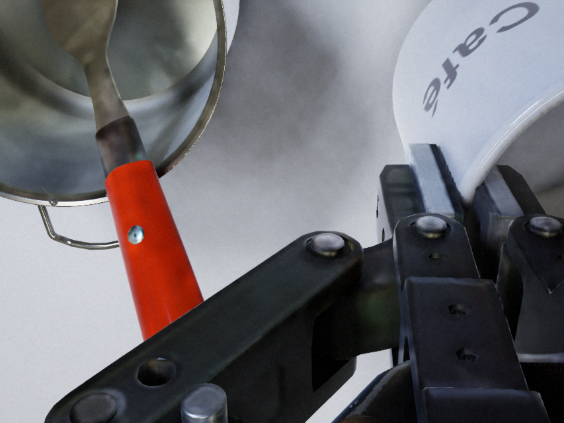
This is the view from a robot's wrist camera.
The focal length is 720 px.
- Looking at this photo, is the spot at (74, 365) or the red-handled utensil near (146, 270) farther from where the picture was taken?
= spot at (74, 365)
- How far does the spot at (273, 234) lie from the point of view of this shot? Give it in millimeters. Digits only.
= 279
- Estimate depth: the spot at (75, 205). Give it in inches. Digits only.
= 7.8
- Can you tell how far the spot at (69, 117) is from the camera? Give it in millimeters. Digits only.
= 248
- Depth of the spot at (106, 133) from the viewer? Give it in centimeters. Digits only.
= 19.0
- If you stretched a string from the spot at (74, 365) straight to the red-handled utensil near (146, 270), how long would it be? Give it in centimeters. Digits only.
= 15.7
